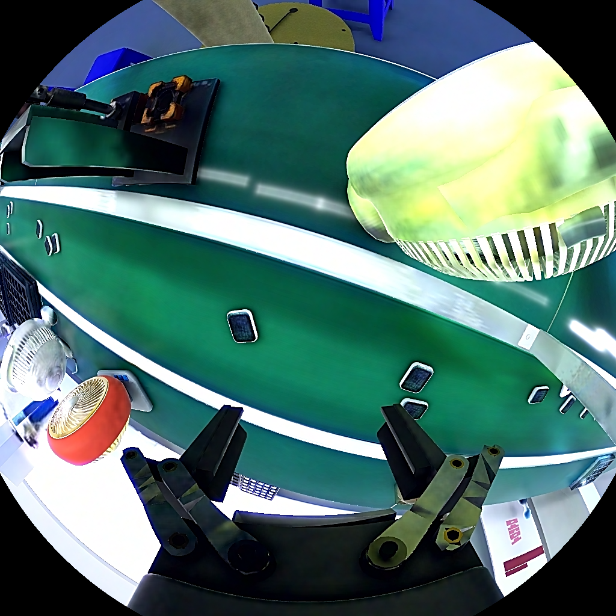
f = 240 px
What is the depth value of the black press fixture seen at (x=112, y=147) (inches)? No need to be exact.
Approx. 5 inches

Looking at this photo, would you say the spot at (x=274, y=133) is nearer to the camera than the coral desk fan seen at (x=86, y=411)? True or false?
True

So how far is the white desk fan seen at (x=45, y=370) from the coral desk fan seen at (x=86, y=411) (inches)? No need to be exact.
Approx. 11 inches

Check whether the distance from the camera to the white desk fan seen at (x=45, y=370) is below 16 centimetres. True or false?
False

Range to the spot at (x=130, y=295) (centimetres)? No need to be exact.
Approx. 35 centimetres

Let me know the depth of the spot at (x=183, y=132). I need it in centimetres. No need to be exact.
Approx. 23 centimetres

